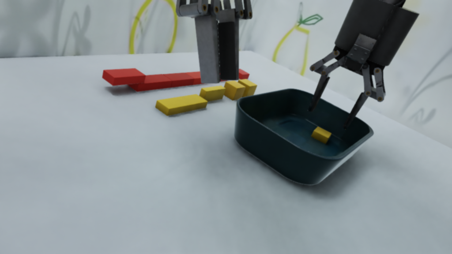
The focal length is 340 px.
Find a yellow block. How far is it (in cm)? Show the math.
Location: (325, 137)
Endpoints: (313, 131), (328, 138)
Apparent size = sqrt((328 - 313)**2 + (138 - 131)**2) = 17 px
Real size ~ 2.9 cm
Distance from the camera = focal length * real size / apparent size = 340 * 2.9 / 17 = 58.0 cm
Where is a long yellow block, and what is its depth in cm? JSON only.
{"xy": [192, 104], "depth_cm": 52.7}
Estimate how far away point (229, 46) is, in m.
0.374
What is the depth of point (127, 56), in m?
0.659
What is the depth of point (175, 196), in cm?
34.5
